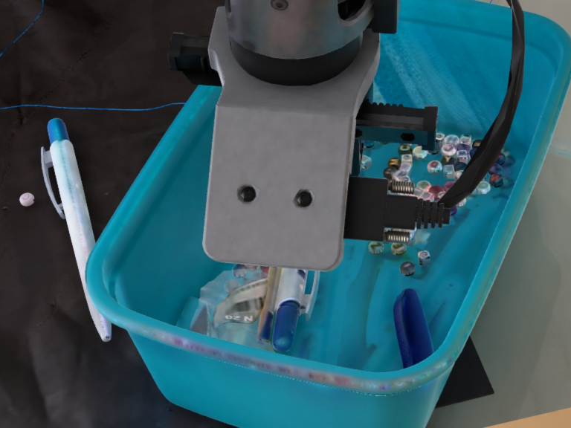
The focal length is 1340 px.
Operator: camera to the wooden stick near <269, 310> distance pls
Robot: Somewhere near 55.4 centimeters.
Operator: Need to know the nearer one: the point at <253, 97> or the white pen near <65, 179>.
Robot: It looks like the point at <253, 97> is nearer.
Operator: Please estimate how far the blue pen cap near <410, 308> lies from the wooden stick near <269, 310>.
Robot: Roughly 5.8 centimeters in a straight line.
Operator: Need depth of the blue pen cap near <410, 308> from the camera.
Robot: Its depth is about 54.6 centimeters.
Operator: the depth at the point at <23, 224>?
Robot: Roughly 62.3 centimeters from the viewpoint.
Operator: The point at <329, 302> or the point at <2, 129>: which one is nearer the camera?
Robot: It looks like the point at <329, 302> is nearer.
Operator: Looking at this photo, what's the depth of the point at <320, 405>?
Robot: 48.5 centimeters, roughly.
